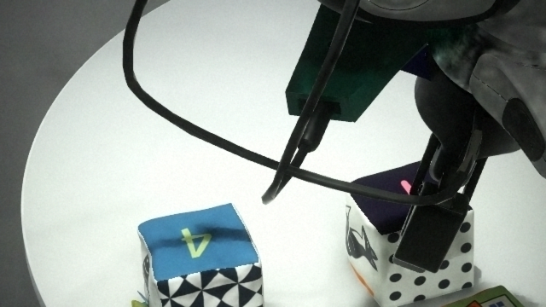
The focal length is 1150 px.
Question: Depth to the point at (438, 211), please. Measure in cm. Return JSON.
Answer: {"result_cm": 63.2}

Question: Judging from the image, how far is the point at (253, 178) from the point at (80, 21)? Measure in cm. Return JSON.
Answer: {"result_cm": 77.3}

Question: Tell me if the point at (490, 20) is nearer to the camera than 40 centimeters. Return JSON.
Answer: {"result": false}

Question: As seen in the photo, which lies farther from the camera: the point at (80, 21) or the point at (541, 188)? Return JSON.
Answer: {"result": "point at (80, 21)"}

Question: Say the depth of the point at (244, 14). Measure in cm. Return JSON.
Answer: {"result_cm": 131.9}

